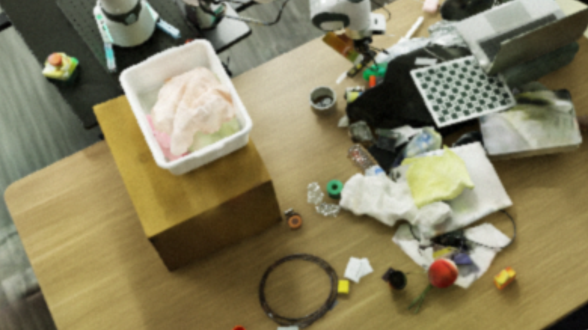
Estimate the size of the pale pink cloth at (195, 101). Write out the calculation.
Physical span ≈ 21.4 cm
Edges: (155, 129), (221, 85)
Span in pixels = √((221 - 155)² + (129 - 85)²) = 79 px
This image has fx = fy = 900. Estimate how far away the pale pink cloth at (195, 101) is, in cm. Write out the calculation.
Depth = focal length · physical span / span in pixels = 900 · 21.4 / 79 = 243.8 cm
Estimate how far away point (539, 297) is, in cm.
253.8
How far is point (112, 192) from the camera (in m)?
2.718
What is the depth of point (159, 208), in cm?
239.8
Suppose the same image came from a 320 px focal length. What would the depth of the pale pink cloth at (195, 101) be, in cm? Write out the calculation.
Depth = focal length · physical span / span in pixels = 320 · 21.4 / 79 = 86.7 cm
